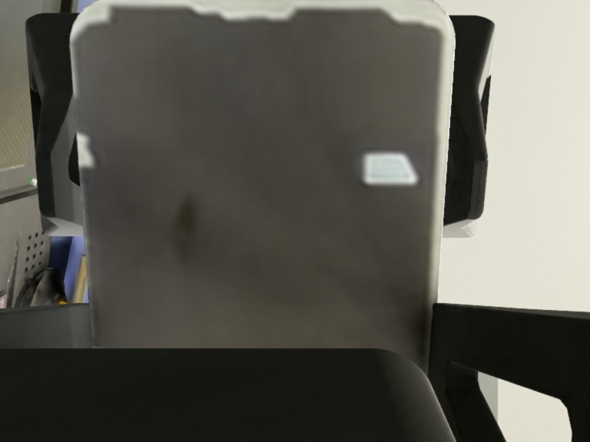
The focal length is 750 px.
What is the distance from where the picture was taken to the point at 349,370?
0.06 metres

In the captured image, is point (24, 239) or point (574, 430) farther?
point (24, 239)

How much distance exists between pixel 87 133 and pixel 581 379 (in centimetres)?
9.0

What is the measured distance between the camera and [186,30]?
0.13m

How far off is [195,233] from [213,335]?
2.1cm

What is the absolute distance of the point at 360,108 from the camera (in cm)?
13.3

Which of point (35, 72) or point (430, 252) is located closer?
point (430, 252)

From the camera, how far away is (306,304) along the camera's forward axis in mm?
143

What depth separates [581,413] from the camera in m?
0.09

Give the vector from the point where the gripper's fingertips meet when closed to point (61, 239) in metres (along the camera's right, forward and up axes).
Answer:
(-0.128, 0.282, 0.012)

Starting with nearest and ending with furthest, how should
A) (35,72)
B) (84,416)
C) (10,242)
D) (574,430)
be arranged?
(84,416), (574,430), (35,72), (10,242)

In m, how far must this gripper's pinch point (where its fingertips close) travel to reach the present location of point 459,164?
0.06

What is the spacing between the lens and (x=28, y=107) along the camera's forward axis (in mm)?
356

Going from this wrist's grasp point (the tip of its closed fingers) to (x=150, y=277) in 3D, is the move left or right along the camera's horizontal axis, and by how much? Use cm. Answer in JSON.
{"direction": "left", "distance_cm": 2.0}

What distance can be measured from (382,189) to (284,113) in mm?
23

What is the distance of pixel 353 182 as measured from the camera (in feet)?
0.45

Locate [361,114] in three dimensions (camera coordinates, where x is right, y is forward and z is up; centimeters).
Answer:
(1.2, 13.3, 1.9)

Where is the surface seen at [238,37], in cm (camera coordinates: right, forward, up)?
(-1.0, 12.9, 3.1)

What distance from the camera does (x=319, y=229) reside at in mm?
139

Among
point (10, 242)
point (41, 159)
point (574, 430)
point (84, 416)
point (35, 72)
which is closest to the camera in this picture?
point (84, 416)

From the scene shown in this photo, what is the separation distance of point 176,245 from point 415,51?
2.18 inches

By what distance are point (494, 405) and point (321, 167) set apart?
4.830 ft

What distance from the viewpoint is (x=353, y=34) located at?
0.13m

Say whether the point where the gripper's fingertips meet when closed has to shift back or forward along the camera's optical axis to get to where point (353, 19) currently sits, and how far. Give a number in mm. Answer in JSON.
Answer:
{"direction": "back", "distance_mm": 19}

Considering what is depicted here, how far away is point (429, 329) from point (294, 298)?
0.03 metres

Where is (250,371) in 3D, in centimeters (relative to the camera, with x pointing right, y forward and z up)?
(-0.4, 6.4, -1.3)
